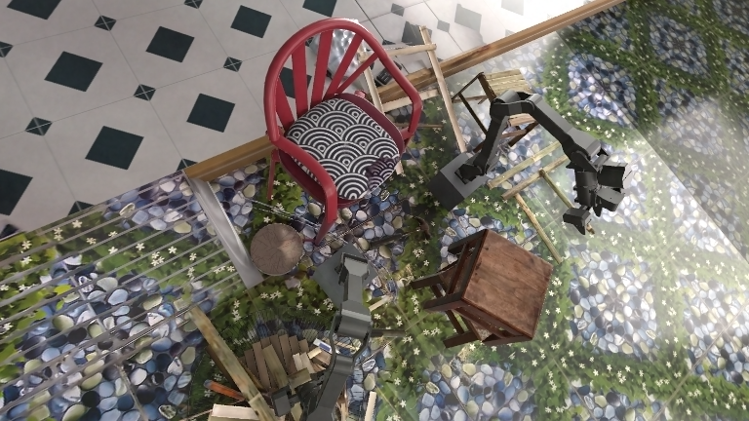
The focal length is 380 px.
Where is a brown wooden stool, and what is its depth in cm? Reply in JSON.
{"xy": [491, 290], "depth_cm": 103.6}
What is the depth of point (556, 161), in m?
1.74
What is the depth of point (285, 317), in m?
1.20
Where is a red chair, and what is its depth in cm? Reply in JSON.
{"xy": [357, 98], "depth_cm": 123.5}
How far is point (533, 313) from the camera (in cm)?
104.4
